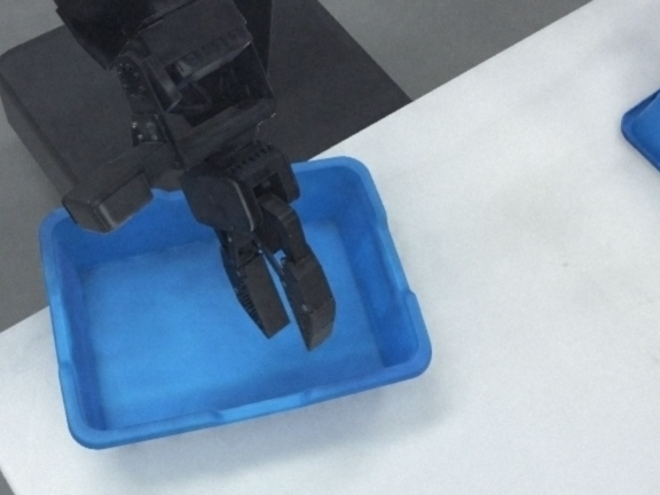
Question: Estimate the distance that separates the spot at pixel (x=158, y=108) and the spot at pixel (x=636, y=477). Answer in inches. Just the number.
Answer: 21.8

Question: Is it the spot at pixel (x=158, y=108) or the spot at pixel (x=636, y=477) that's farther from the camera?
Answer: spot at pixel (x=636, y=477)

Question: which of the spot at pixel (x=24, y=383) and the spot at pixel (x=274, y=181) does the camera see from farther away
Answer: spot at pixel (x=24, y=383)

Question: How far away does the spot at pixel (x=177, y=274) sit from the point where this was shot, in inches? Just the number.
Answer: 39.4

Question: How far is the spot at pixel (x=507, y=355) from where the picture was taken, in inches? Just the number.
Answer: 39.0

